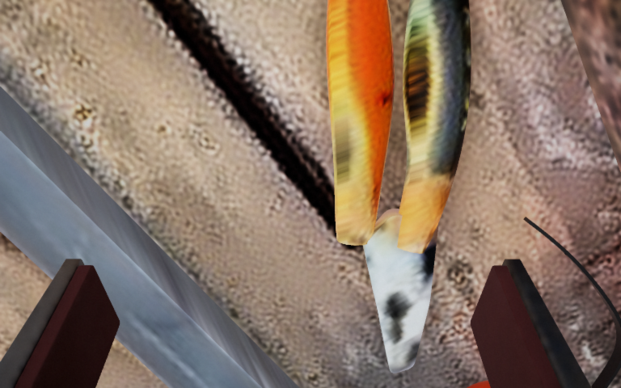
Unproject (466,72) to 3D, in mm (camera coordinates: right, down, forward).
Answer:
(63, -49, 178)

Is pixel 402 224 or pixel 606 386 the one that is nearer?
pixel 402 224

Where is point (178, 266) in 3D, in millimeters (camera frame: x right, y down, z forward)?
(-66, 36, 220)

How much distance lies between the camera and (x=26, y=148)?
184mm

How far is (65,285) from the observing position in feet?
0.314

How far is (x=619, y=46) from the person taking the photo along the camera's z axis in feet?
0.543

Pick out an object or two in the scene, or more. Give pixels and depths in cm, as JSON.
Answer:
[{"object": "pliers", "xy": [360, 95], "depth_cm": 17.8}]

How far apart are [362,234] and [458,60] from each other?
82mm

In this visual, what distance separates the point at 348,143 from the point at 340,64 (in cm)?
3.2

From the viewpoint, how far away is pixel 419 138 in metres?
0.184

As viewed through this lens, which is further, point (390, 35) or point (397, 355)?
point (397, 355)

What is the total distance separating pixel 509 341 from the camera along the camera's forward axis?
9.3 cm

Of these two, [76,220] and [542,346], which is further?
[76,220]

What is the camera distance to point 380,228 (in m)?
0.198

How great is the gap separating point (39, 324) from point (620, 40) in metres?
0.203

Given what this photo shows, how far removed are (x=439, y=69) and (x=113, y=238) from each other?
154mm

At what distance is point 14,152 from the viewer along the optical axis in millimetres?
180

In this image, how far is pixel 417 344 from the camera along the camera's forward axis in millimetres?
214
